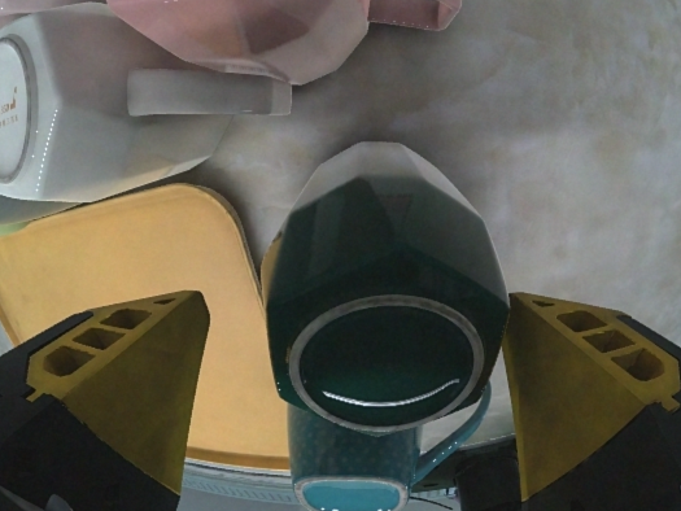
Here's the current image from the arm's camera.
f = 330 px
Check whether the surface at 536,253 sits less than 24 cm away from the jaw tips. Reply YES or NO.
YES
Give the distance from the end effector fingertips to the surface at 271,8.
~8.5 cm
Need to align with the surface at 564,174: what's my horizontal and vertical correction?
right: 12.0 cm; up: 1.2 cm
